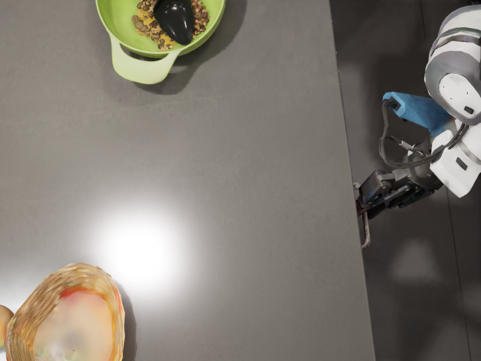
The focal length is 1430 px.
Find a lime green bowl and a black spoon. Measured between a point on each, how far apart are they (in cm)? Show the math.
Lime green bowl: at (111, 17), depth ≈ 207.9 cm
Black spoon: at (182, 18), depth ≈ 208.8 cm
Difference across the image ≈ 10.4 cm
Depth difference = 208.8 - 207.9 = 0.9 cm
Straight-line distance = √(difference across the image² + depth difference²) = √(10.4² + 0.9²) = 10.4 cm
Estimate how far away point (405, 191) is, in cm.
207.1
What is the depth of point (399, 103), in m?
2.01
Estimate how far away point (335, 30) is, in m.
3.03
